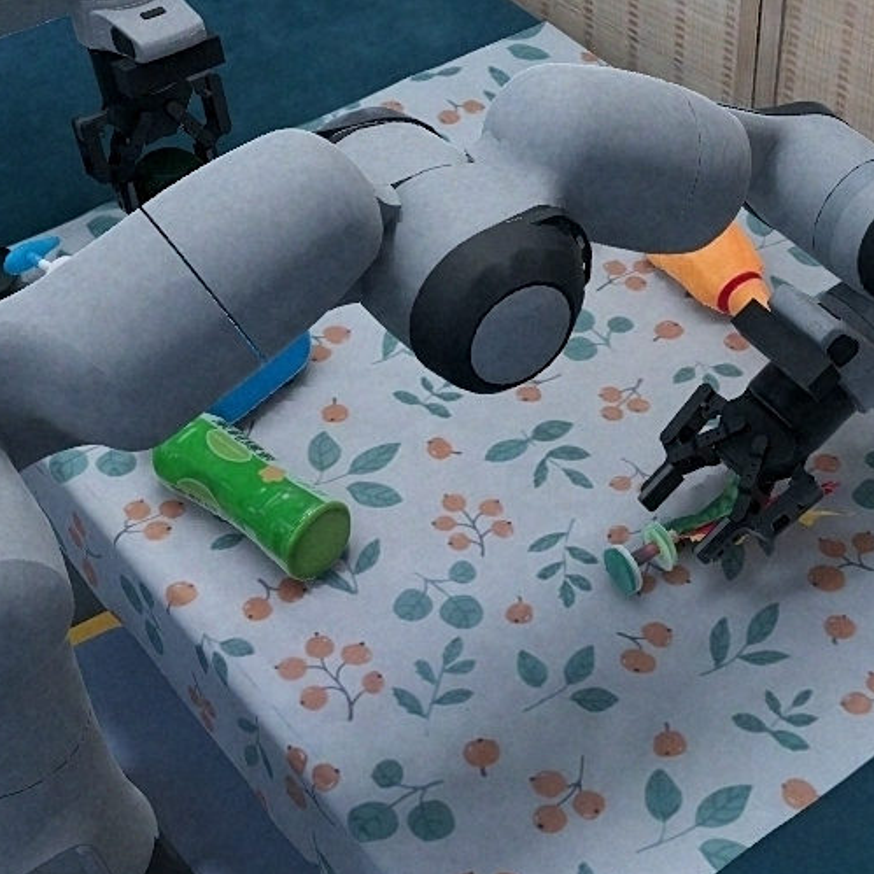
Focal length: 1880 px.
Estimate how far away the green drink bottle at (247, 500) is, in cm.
142.8
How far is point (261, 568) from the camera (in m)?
1.45
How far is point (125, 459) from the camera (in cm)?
153.3
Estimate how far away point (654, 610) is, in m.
1.43
